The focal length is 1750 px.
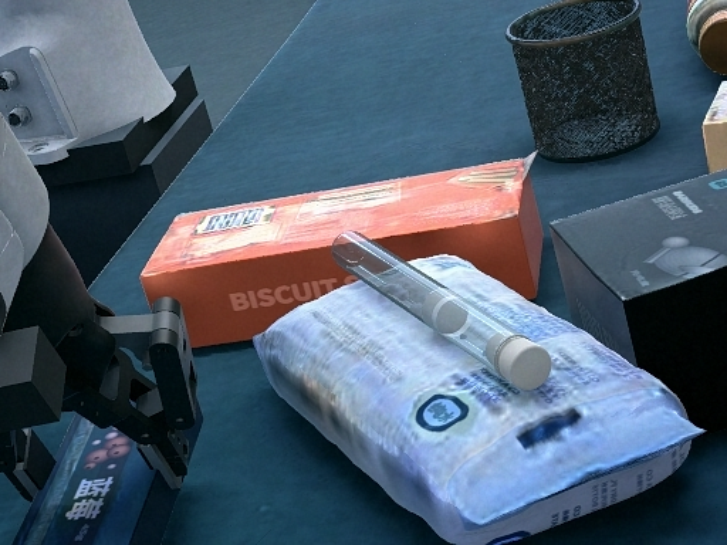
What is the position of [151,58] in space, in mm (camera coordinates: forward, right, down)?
(1403, -170, -171)

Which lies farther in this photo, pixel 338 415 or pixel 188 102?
pixel 188 102

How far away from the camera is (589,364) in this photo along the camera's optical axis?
2.494ft

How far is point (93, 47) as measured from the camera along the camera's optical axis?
1.350 m

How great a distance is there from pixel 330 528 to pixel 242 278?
0.227 m

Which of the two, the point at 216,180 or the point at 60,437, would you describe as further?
the point at 216,180

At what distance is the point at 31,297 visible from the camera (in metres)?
0.666

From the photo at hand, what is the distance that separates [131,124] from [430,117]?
24.4 centimetres

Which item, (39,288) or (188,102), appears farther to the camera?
(188,102)

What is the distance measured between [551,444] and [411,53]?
0.755m

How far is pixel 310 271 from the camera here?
97.5 cm

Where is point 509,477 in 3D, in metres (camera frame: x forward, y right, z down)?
(0.717, 0.060, 0.084)

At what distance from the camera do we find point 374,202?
1.009m

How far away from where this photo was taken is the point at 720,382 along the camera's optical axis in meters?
0.778

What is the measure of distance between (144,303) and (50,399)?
18.46 inches

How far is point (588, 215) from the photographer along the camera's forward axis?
0.846 meters

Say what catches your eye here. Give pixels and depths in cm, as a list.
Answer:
- black mesh pen holder (616,128): 115.4 cm
- clear test tube (416,291): 81.9 cm

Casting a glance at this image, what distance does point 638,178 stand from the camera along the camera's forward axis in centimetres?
107.8
